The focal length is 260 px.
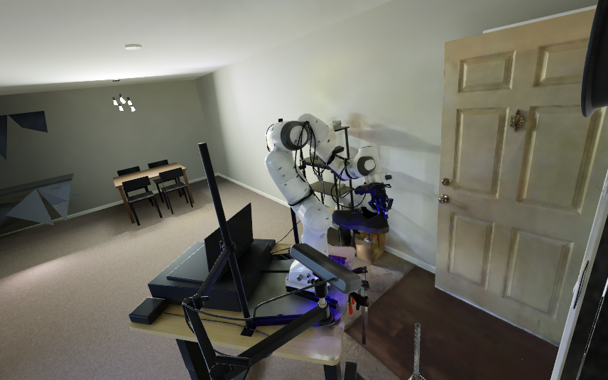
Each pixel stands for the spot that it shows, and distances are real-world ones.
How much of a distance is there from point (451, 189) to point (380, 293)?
1.169 m

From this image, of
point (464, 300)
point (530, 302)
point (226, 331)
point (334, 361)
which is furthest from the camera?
point (464, 300)

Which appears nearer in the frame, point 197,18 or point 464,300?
point 197,18

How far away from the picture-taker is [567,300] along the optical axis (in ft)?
5.500

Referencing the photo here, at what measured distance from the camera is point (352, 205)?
3.225m

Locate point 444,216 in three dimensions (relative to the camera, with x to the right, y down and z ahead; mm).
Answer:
(1148, 218, 2142)

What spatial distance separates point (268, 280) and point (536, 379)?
6.039 ft

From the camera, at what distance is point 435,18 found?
1.948 meters

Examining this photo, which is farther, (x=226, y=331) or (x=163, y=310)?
(x=163, y=310)

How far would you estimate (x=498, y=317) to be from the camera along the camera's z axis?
205.9 cm

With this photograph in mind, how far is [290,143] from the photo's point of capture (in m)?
0.899

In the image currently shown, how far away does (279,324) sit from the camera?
1045mm

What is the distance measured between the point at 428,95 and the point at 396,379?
2.122 metres

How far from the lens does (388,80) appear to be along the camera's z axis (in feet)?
7.894

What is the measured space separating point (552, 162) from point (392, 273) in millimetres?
1682

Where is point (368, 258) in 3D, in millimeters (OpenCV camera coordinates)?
(720, 761, 2941)

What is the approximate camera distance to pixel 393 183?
2.737 meters
